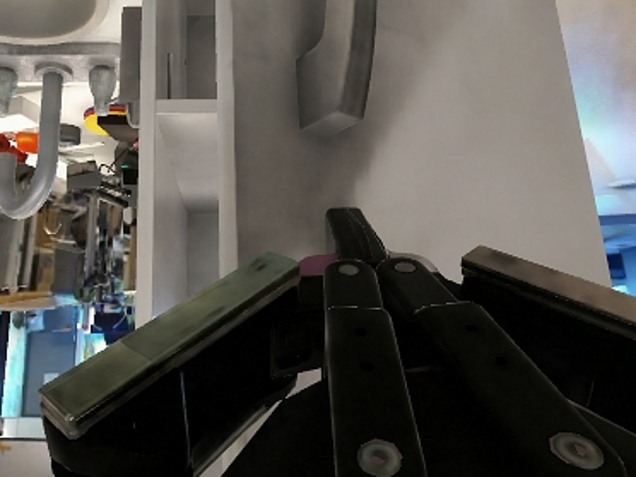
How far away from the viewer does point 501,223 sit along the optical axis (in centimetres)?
25.5

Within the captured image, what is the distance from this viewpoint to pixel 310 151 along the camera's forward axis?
0.18m

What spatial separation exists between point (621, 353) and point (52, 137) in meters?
0.51

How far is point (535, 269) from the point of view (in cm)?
12.1

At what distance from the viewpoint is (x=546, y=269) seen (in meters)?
0.12

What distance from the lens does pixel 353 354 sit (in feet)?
0.30

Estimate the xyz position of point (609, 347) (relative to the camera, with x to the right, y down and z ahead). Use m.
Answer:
(0.054, 0.020, 0.110)

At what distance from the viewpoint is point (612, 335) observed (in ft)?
0.36

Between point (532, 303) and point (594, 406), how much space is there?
0.02m

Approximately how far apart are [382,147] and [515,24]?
0.16 metres

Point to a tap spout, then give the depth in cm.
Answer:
(52,118), 49.8 cm

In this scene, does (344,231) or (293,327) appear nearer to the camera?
(293,327)

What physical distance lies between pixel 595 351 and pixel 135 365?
8.5cm

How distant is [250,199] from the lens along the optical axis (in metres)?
0.16

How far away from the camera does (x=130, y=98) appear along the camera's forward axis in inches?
12.85

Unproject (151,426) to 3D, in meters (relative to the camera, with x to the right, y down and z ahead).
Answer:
(-0.027, 0.029, 0.086)

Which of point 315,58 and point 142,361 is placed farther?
point 315,58

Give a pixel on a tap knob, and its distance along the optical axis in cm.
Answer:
(2, 76), 49.2 cm

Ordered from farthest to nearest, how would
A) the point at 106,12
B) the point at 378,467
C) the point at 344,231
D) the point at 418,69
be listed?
the point at 106,12 > the point at 418,69 > the point at 344,231 > the point at 378,467
